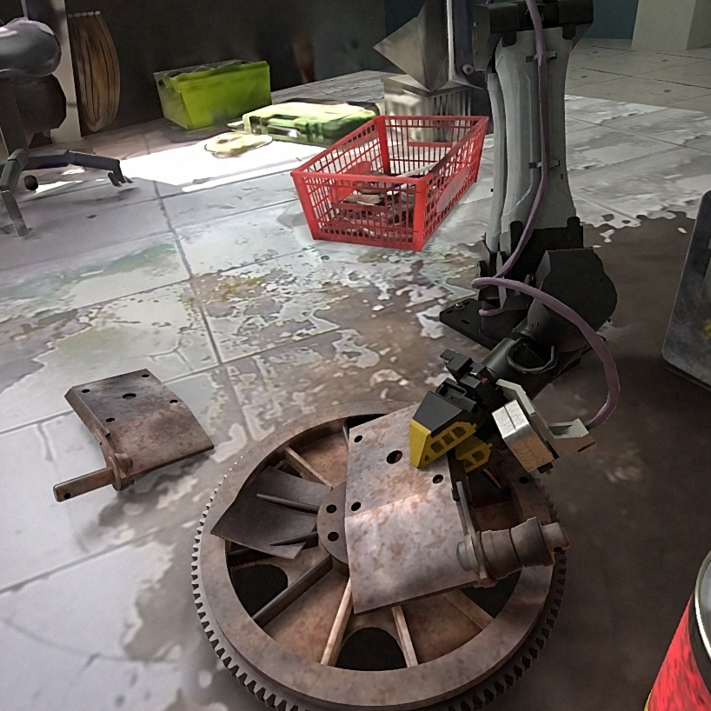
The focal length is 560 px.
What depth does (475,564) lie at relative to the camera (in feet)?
1.39

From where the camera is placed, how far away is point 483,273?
0.68m

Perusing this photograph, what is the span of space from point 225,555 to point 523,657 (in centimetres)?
24.5

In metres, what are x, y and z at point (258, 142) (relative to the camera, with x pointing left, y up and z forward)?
(0.300, 0.657, 1.686)

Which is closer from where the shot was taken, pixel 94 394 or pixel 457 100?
pixel 94 394

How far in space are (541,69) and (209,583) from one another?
1.720 feet

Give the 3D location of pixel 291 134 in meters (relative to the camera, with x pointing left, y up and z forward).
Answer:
(0.195, 0.674, 1.665)

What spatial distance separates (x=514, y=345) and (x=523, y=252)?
0.306 ft

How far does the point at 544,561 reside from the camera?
0.41m

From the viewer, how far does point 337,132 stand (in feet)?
5.22

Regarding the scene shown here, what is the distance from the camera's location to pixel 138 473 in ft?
1.97

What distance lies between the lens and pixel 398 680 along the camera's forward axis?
0.40 metres

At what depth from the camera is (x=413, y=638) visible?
1.436 ft

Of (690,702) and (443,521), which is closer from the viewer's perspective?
(690,702)

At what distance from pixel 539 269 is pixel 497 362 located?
3.50 inches

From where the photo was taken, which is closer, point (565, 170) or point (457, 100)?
point (565, 170)

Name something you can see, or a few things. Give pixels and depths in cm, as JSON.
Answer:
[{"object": "red plastic basket", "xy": [340, 193], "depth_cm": 116.9}, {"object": "dark curved metal plate", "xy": [249, 528], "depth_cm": 50.8}, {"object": "rusty metal bracket", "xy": [443, 554], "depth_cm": 44.0}]

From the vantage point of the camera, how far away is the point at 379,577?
1.486 ft
